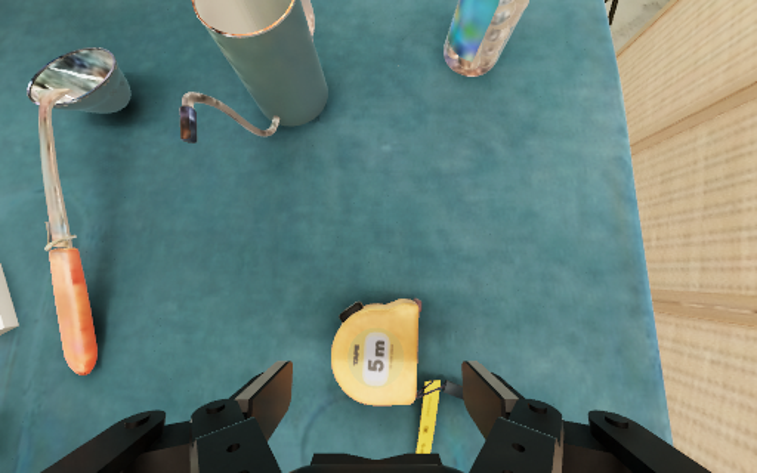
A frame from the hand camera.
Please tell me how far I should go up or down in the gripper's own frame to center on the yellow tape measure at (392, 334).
Up: 1.3 cm.

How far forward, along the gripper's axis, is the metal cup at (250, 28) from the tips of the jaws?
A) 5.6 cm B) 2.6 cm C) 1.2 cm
B

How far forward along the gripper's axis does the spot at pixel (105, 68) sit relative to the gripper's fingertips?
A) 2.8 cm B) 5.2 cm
B

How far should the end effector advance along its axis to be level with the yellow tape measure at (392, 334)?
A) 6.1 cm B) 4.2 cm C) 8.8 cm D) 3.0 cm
D

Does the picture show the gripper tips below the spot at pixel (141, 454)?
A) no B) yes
A

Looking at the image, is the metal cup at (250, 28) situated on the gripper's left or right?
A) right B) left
B

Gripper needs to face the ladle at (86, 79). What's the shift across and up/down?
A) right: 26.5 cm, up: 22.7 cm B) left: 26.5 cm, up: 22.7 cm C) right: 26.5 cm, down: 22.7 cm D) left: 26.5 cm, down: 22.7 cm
B

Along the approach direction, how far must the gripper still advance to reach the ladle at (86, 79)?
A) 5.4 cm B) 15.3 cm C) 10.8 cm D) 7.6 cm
A

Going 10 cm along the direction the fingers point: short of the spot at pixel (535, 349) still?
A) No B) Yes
A

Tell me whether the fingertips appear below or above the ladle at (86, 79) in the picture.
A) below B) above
A

